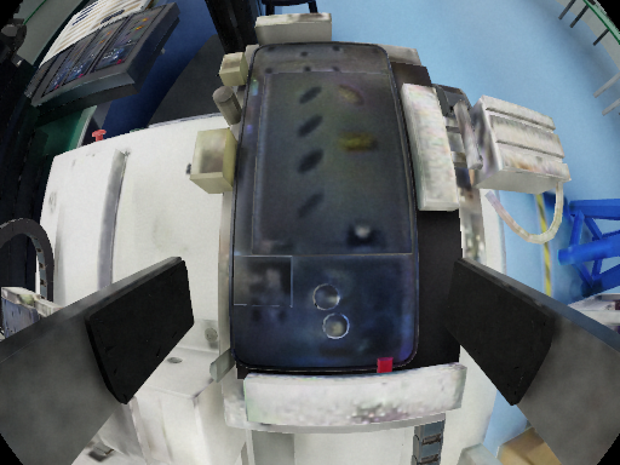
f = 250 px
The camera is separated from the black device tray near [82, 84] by 24 cm.
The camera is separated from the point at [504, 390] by 4 cm.
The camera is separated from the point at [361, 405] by 8 cm.
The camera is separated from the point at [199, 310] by 19 cm.
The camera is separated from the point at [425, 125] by 9 cm.
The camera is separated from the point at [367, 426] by 9 cm.
